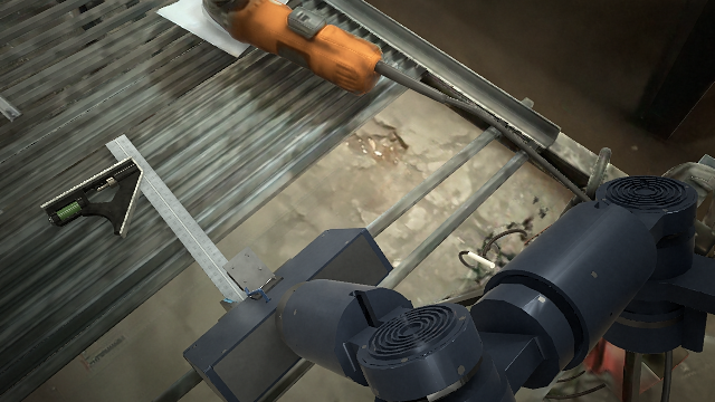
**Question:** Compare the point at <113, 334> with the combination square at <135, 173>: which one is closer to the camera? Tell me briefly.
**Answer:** The combination square at <135, 173> is closest.

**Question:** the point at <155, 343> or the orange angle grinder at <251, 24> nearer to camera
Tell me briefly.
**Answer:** I'd say the orange angle grinder at <251, 24>.

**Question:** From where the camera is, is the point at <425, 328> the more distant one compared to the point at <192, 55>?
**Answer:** No.

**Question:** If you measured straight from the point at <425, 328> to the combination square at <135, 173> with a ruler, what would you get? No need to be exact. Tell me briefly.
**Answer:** About 0.48 m, straight-line.

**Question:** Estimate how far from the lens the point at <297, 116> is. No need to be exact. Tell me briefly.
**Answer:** 0.72 m from the camera.

